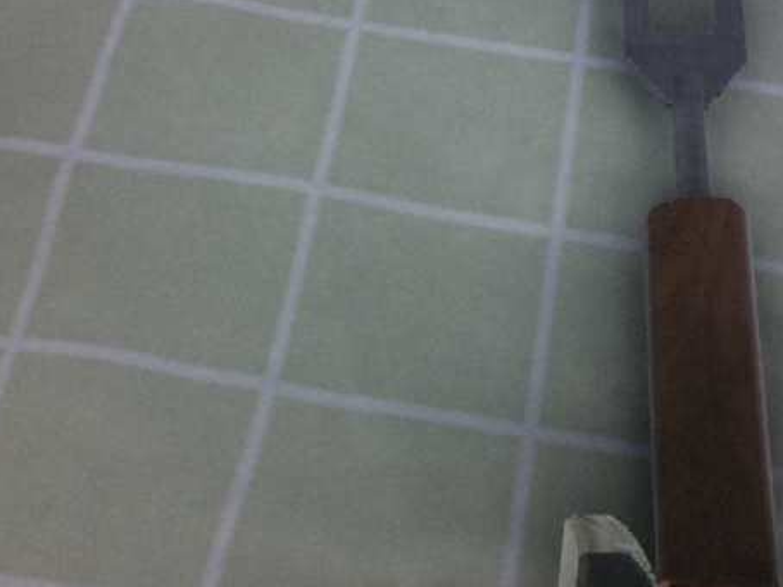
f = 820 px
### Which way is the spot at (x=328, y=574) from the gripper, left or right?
left

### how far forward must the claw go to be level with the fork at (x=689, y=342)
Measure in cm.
2.5

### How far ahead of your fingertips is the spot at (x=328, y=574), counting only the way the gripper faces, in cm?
1.8

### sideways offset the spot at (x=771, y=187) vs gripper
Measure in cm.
right by 2.5

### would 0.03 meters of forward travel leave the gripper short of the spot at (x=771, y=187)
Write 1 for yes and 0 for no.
1

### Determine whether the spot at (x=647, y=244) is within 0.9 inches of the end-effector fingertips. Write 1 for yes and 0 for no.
0

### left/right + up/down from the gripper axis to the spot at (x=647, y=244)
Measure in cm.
left by 0.3, up by 3.8

